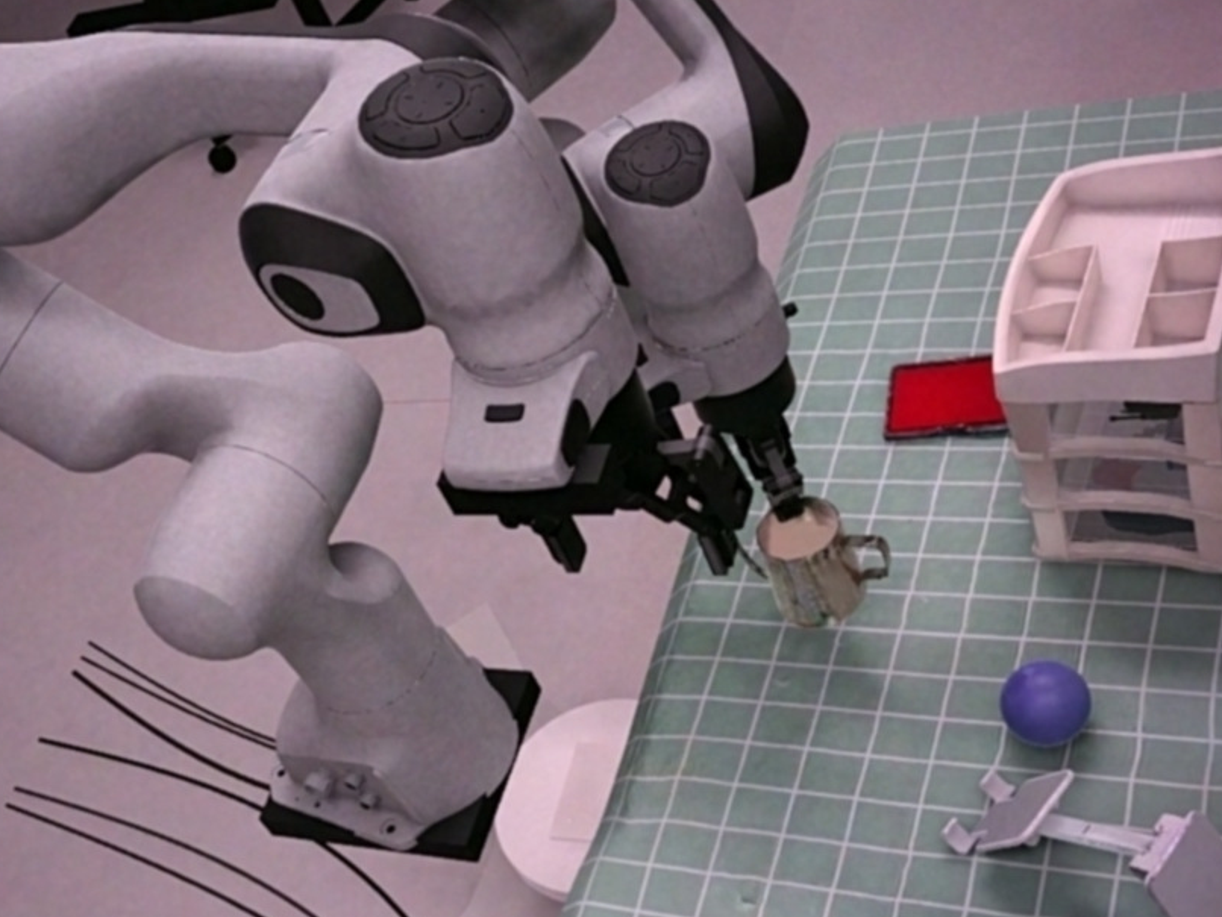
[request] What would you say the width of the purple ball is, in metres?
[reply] About 0.06 m.
